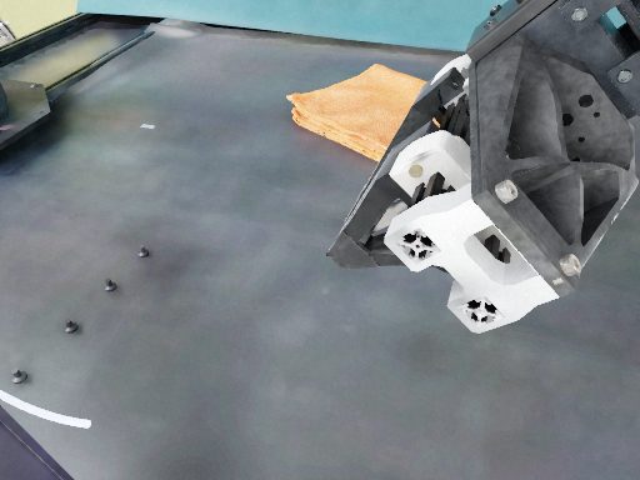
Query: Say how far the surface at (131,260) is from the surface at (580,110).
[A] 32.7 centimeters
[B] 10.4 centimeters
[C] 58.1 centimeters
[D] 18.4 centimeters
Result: A
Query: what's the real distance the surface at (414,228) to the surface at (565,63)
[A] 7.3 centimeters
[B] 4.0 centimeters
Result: A
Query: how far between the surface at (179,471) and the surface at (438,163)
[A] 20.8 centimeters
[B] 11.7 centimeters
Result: A
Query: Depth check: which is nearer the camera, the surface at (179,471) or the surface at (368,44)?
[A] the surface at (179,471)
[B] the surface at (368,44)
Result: A
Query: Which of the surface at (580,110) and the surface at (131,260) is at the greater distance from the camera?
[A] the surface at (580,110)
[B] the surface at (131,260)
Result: B
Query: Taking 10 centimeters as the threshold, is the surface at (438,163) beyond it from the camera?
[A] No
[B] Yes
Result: B
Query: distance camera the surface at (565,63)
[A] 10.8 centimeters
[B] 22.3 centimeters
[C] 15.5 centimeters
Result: C
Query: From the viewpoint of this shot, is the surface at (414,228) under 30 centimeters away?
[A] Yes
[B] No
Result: A
